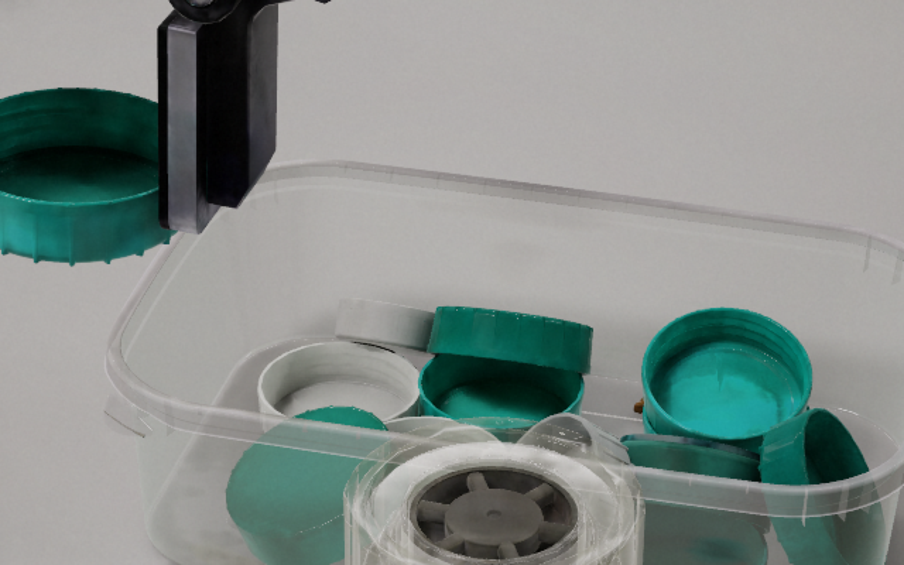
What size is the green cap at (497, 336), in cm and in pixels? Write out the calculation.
Actual span ≈ 3.9 cm
Opposite edges: (432, 328), (591, 349)
Span in the image = sqrt((591 - 432)^2 + (349 - 328)^2) = 160 px
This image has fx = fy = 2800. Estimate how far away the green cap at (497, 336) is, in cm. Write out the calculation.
Depth = focal length * actual span / span in the image = 2800 * 3.9 / 160 = 68.2 cm
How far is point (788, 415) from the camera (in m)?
0.671
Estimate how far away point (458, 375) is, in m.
0.698
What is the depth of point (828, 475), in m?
0.645
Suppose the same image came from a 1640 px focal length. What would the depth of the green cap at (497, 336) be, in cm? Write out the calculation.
Depth = focal length * actual span / span in the image = 1640 * 3.9 / 160 = 40.0 cm
